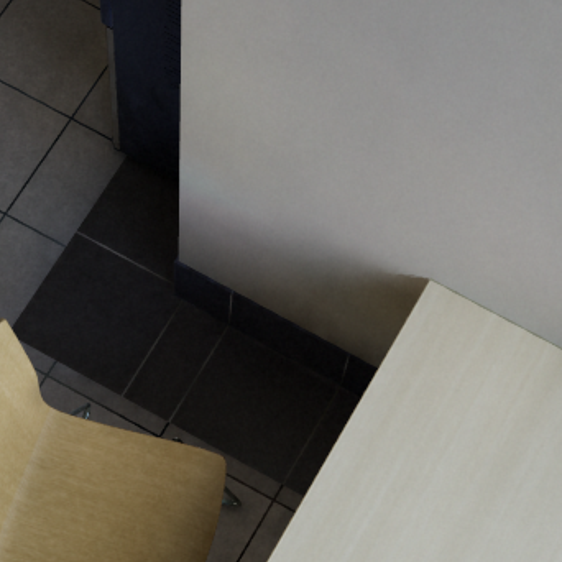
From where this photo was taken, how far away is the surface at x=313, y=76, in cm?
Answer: 294
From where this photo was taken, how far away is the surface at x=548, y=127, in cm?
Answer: 270
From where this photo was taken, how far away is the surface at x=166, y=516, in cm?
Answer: 340
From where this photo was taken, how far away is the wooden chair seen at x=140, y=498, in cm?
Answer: 342
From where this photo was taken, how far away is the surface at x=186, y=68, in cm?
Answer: 315
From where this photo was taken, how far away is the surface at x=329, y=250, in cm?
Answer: 347
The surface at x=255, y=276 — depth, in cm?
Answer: 378
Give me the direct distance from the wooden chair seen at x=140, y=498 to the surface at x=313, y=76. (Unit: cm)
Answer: 97
